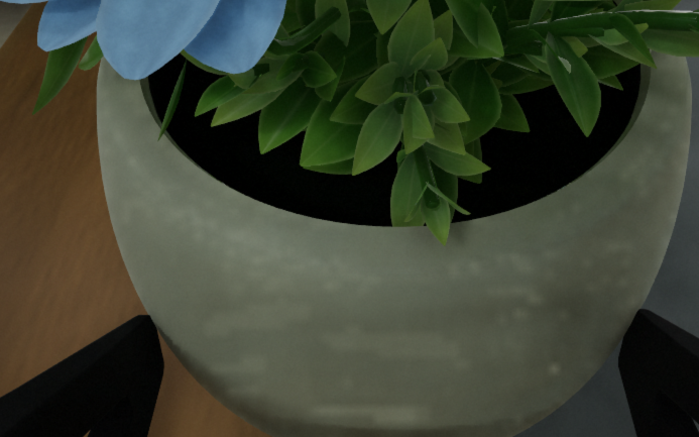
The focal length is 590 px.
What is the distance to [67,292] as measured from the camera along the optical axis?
234mm

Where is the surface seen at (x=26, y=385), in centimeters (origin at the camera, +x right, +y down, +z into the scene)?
(-4.4, 2.3, 8.7)

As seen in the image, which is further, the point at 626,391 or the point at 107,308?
the point at 107,308

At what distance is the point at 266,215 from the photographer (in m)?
0.08

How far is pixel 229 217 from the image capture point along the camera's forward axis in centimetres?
8.0

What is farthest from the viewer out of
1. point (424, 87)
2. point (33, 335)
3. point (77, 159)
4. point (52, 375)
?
point (77, 159)

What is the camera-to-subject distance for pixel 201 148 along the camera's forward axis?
102mm

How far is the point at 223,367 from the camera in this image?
99 millimetres

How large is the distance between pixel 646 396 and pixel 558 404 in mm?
15

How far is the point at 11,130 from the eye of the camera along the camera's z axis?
28.6cm

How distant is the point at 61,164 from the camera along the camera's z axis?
27.2 cm

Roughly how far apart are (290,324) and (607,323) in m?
0.05

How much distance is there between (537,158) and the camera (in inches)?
3.81

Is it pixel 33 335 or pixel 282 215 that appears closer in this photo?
pixel 282 215

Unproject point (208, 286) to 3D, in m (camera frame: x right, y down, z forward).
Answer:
(-0.020, 0.009, 0.086)

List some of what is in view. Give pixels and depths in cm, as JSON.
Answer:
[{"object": "potted plant", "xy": [354, 105], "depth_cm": 6.8}]

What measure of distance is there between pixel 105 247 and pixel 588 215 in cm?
21.1
